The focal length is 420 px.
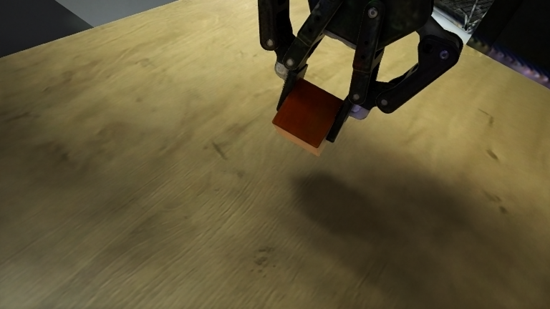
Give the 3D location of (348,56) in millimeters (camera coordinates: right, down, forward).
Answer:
(93, -124, 535)

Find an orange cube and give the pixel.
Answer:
(296, 120)

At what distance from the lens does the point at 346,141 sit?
0.416 m

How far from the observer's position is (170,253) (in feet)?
0.932

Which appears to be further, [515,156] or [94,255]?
[515,156]

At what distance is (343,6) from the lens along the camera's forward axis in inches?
10.12

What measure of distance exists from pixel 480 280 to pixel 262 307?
18.4 centimetres

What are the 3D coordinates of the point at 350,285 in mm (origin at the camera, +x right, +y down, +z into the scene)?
(54, 94, 303)

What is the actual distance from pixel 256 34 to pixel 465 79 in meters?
0.294

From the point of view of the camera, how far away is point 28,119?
33.3cm

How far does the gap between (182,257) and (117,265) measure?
0.137 ft

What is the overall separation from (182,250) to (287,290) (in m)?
0.077

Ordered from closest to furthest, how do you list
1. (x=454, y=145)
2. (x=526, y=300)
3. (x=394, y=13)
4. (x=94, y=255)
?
(x=394, y=13)
(x=94, y=255)
(x=526, y=300)
(x=454, y=145)

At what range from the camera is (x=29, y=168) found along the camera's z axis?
0.991 feet

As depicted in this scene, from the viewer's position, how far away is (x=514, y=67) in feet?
2.706

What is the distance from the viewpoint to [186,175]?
0.334 metres

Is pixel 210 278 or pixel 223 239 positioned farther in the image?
pixel 223 239

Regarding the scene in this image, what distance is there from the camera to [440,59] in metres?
0.244
